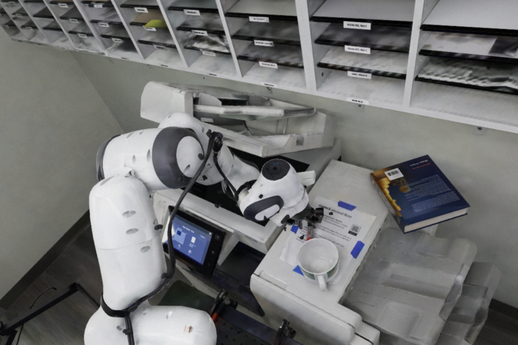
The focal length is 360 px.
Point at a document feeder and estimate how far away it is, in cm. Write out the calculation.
Position in the image: (267, 133)
Opposite edges: (140, 99), (333, 142)
Size in pixels = √((333 − 140)² + (142 − 99)²) = 198 px
Physical size ≈ 70.9 cm
Depth = focal length × physical size / size in pixels = 360 × 70.9 / 198 = 128.9 cm
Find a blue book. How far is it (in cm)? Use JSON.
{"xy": [398, 188], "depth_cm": 115.0}
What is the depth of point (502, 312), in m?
1.774
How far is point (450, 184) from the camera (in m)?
1.105
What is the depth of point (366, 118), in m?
1.359
